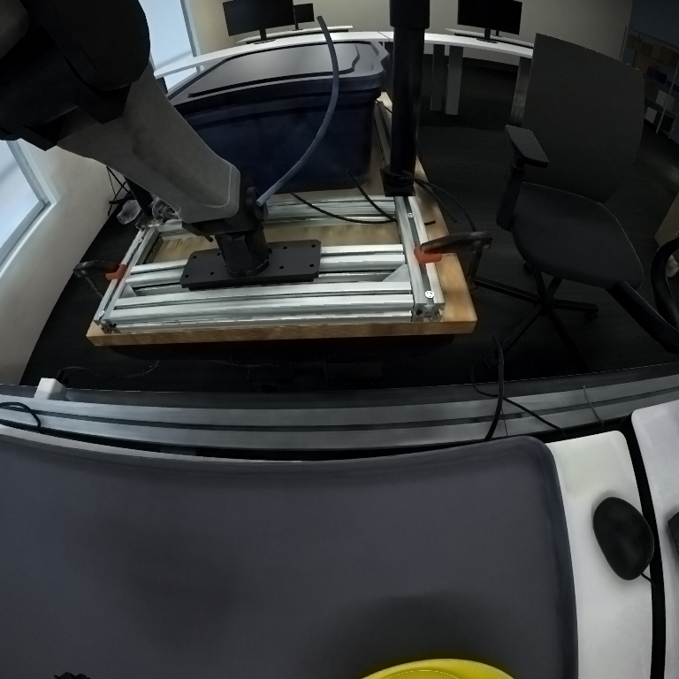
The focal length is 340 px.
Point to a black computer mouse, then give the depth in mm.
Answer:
(621, 534), 220 mm

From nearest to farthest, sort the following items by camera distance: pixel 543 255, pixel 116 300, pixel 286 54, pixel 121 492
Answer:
pixel 121 492
pixel 116 300
pixel 286 54
pixel 543 255

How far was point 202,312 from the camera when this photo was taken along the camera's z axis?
16.64 inches

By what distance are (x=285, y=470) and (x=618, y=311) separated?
5.763 ft

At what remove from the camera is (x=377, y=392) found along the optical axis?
0.646 metres

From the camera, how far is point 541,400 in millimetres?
489

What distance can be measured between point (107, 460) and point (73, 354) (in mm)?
1493

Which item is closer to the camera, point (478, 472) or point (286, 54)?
point (478, 472)

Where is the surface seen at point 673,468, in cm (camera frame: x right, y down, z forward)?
(40.9, 15.8, 25.8)

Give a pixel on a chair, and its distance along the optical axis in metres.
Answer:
[563, 149], 0.899 metres

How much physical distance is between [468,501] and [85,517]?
0.430 metres

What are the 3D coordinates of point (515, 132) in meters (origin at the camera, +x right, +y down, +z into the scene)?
(0.497, -0.584, 0.758)

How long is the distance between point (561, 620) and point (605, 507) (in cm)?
12.4

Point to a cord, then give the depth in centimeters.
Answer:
[329, 41], 33.8 centimeters

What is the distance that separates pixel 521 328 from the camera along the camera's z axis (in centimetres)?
115.7

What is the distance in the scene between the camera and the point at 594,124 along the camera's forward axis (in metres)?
0.779

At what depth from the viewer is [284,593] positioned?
0.254m

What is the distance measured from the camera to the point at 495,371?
3.899 ft

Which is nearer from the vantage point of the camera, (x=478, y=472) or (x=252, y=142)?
(x=478, y=472)

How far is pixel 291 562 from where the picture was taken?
272 millimetres
